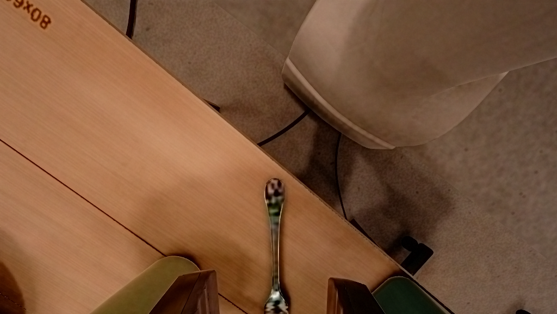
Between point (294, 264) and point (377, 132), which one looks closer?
point (294, 264)

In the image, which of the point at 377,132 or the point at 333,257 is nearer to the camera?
the point at 333,257

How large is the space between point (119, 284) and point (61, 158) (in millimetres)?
135

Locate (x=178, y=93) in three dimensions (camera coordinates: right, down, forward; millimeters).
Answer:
(-86, -54, 138)

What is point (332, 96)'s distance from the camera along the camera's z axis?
1.197 ft

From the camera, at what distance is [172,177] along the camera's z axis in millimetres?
150

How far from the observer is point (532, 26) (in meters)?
0.12

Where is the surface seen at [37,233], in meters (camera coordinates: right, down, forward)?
(-0.237, 0.075, 0.159)

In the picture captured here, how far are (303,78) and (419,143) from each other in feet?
0.97

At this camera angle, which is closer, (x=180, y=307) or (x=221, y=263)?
(x=180, y=307)

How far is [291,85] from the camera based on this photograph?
0.47 metres

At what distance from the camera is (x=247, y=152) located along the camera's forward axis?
14.6 cm

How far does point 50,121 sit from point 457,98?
1.799 feet

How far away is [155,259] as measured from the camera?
16.2 centimetres

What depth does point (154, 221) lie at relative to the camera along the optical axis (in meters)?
0.16

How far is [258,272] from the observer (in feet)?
0.54

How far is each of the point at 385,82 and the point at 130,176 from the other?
0.36m
